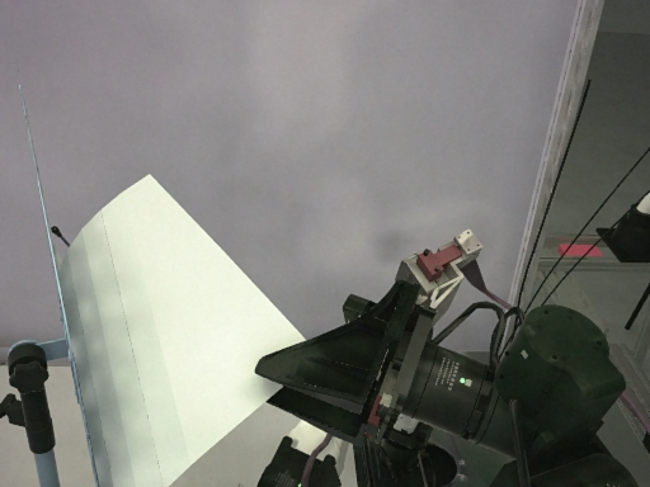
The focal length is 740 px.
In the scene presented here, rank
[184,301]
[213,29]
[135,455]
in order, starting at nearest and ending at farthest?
[135,455] → [184,301] → [213,29]

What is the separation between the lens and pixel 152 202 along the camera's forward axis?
602 millimetres

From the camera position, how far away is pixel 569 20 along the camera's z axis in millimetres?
1192

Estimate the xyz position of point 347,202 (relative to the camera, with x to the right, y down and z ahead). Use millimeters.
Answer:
(40, -75, 1336)

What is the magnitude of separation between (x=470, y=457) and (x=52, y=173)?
0.870 m

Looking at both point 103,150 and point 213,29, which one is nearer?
point 213,29

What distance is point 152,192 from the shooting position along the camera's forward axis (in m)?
0.606

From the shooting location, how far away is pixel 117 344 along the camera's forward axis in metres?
0.551

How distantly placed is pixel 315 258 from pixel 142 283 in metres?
0.835

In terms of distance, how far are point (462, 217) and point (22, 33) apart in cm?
80.9

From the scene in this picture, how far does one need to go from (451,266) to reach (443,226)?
0.805 m

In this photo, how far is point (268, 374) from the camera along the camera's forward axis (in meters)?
0.515

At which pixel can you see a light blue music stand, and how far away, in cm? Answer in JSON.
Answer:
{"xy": [27, 370], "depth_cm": 64.8}

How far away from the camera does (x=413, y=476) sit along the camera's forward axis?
3.959 ft

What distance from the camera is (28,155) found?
4.089 ft

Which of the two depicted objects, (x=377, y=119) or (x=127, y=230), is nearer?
(x=127, y=230)

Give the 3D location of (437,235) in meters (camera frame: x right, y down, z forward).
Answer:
(0.211, -0.016, 1.386)

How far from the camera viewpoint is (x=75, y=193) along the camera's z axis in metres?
1.289
